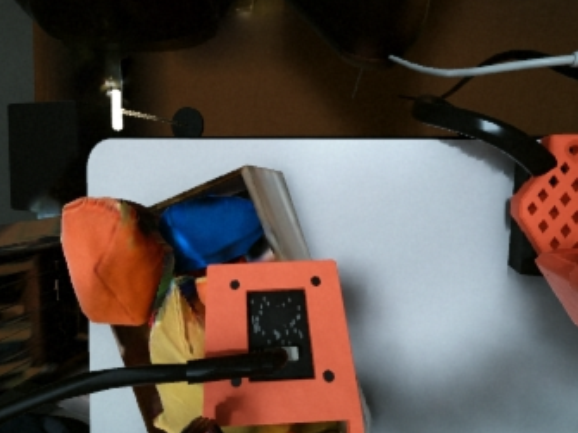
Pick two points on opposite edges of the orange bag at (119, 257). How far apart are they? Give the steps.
Actual size ≈ 8.2 cm
Edges: (103, 197), (138, 325)
Apparent size = √((138 − 103)² + (325 − 197)²) = 133 px
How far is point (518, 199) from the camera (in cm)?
19.7
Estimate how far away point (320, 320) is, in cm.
10.9
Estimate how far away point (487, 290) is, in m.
0.230
